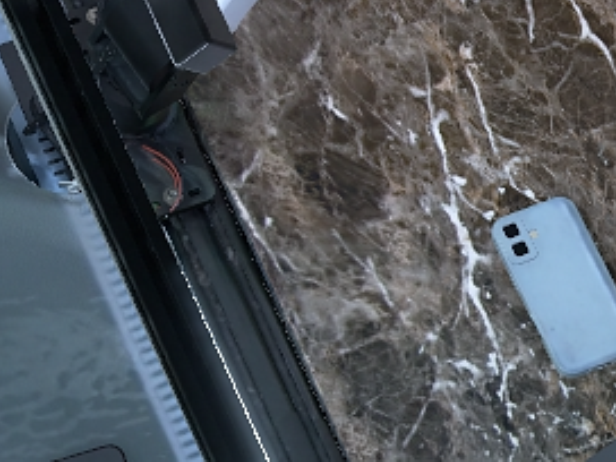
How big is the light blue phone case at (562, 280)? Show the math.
Physical size ~ 15.1 cm
Edges: (526, 208), (605, 366)
Size in the image = sqrt((605 - 526)**2 + (366 - 208)**2) = 177 px
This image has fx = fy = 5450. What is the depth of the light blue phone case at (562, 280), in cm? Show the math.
Depth = focal length * physical size / size in the image = 5450 * 15.1 / 177 = 464.9 cm
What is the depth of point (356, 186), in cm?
445.8
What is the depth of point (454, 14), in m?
4.54
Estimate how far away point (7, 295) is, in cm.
437.5
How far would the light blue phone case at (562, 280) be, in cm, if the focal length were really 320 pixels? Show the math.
Depth = focal length * physical size / size in the image = 320 * 15.1 / 177 = 27.3 cm
